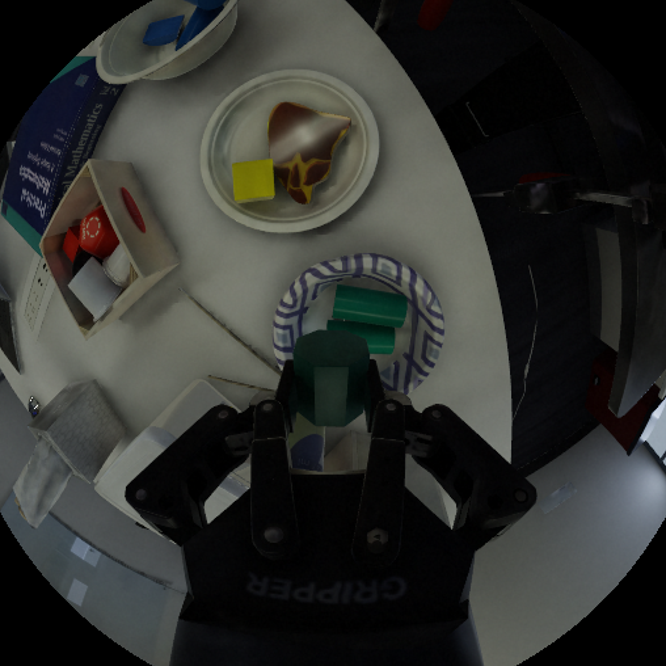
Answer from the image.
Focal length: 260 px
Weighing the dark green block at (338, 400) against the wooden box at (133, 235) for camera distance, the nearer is the dark green block.
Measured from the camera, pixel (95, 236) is 0.159 meters away.
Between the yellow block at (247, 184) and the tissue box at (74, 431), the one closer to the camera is the yellow block.
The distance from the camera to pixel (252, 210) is 0.193 meters.
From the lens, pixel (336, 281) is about 0.222 meters away.
